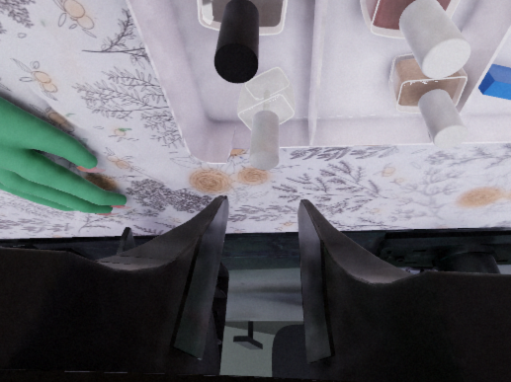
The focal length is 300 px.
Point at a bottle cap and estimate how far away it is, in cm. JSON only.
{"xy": [259, 154], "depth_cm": 14.8}
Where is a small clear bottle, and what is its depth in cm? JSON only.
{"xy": [280, 102], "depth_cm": 16.6}
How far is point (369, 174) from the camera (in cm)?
26.8
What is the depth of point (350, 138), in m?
0.205
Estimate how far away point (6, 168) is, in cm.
21.6
